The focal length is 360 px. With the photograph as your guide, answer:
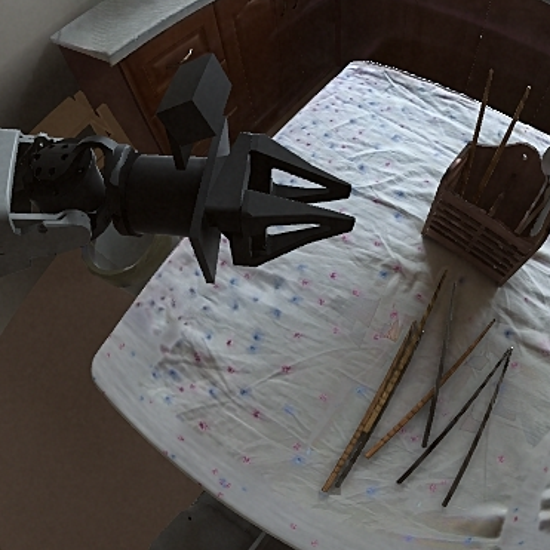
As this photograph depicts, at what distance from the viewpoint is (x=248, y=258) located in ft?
0.803

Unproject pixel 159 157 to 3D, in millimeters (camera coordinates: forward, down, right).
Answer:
(230, -77, -83)

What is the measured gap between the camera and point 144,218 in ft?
0.747

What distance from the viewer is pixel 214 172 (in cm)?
21.7

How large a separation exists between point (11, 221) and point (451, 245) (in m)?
0.493

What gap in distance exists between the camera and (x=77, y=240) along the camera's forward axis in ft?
0.774

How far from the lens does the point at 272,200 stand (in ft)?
0.689

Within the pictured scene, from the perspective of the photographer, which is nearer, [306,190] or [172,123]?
[172,123]

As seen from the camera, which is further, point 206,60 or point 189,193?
point 189,193

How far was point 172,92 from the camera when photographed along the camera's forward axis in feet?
0.507

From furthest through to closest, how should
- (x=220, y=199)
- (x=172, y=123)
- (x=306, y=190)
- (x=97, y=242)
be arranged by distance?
(x=97, y=242) > (x=306, y=190) > (x=220, y=199) > (x=172, y=123)

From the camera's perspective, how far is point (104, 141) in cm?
21.4

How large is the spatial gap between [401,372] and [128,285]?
79.0 cm

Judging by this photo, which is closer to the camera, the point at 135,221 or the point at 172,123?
the point at 172,123

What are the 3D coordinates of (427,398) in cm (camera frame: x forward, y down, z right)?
(38.8, 15.6, 17.6)

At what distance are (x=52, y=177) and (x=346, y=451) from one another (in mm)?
395

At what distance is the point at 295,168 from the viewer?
234 millimetres

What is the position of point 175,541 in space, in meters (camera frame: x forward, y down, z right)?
(0.705, 0.667, -0.278)

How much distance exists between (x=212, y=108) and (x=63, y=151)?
0.443 ft

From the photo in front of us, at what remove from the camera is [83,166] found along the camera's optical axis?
224mm

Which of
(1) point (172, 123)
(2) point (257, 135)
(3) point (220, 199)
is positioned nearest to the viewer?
(1) point (172, 123)

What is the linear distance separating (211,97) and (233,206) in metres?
0.066

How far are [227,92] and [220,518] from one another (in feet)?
3.241
